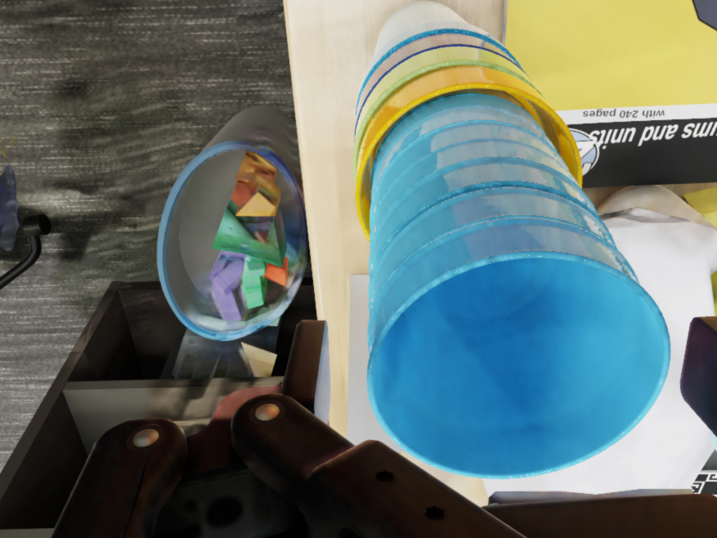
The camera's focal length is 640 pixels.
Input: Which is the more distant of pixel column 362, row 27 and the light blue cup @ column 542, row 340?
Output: pixel column 362, row 27
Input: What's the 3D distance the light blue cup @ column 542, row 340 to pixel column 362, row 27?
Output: 303 mm
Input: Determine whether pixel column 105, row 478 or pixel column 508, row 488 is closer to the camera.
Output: pixel column 105, row 478
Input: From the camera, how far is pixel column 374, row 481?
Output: 84 mm
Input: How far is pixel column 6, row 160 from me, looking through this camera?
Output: 1591 mm
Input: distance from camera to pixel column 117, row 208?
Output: 1661 mm
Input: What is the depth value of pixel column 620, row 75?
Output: 440 mm
